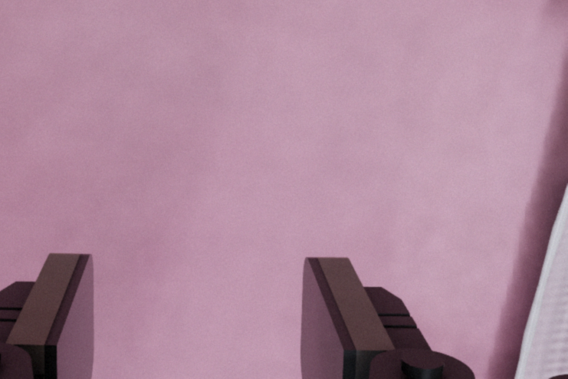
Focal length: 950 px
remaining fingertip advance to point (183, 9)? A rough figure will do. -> about 9 cm
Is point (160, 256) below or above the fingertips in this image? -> above
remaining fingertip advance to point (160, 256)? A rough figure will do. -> about 10 cm
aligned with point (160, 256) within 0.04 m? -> yes
